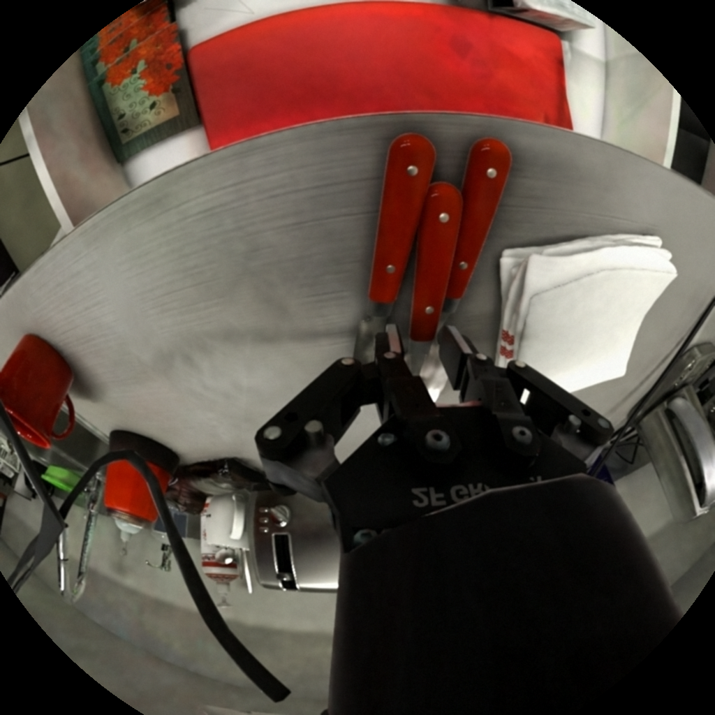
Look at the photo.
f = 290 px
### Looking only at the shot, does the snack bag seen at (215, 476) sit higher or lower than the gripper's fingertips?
Lower

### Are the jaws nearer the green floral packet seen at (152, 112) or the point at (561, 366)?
The point at (561, 366)

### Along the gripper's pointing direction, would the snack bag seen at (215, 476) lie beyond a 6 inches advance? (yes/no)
No

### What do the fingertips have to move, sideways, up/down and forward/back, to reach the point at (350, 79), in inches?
Left: 1.8 inches, up: 8.2 inches, forward: 4.7 inches

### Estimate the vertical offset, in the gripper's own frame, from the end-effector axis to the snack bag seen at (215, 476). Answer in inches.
Down: 9.5 inches

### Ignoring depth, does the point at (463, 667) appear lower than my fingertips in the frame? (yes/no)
Yes

